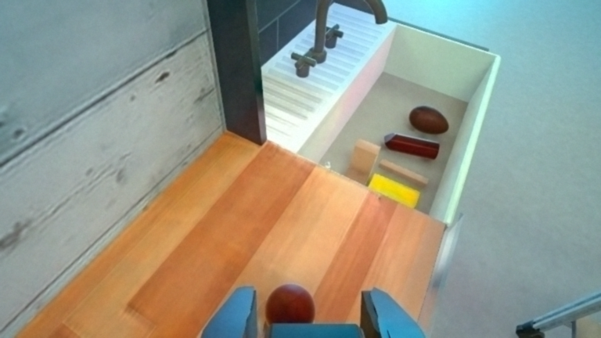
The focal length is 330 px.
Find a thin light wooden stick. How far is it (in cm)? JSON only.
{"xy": [419, 181], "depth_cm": 45.0}
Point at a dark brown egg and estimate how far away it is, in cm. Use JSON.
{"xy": [427, 124], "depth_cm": 49.3}
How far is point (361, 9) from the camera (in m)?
0.564
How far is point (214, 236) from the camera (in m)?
0.290
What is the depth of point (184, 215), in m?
0.301
